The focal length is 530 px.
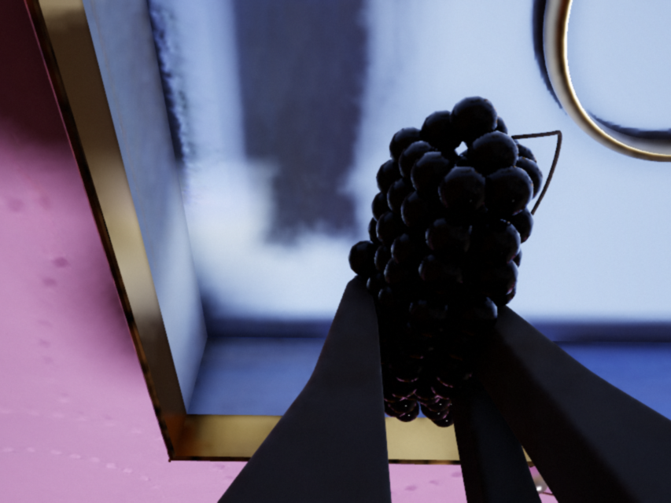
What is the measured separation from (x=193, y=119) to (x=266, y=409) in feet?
0.245

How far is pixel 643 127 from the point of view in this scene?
117 mm

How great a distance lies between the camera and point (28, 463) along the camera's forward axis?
0.204 m

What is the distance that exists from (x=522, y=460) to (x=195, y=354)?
9.3cm

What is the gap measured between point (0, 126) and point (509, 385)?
0.120 m

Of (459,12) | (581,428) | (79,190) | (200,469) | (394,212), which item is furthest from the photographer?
(200,469)

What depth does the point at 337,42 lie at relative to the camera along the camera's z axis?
106 millimetres

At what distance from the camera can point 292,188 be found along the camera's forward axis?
4.99 inches

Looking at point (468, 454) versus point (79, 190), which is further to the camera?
point (79, 190)

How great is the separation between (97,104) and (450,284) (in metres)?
0.060

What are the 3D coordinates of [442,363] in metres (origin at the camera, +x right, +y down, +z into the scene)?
(0.016, 0.016, 0.077)

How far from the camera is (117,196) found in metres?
0.089

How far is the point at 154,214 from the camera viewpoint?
108mm

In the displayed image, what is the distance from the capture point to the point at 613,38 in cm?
10.6

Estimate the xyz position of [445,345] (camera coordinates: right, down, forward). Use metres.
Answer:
(0.015, 0.013, 0.073)

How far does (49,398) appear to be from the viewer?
7.08 inches

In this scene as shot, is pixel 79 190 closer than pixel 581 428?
No
